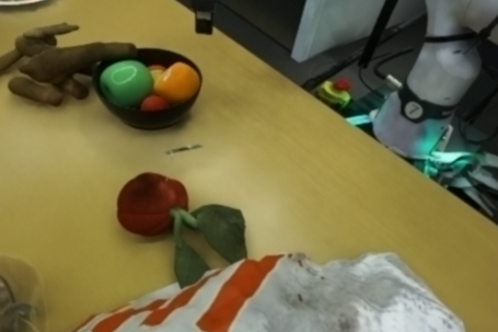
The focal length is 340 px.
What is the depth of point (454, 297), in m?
0.454
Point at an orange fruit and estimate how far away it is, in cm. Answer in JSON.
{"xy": [181, 89], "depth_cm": 52.2}
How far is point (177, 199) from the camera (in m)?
0.409
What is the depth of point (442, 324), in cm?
35.2
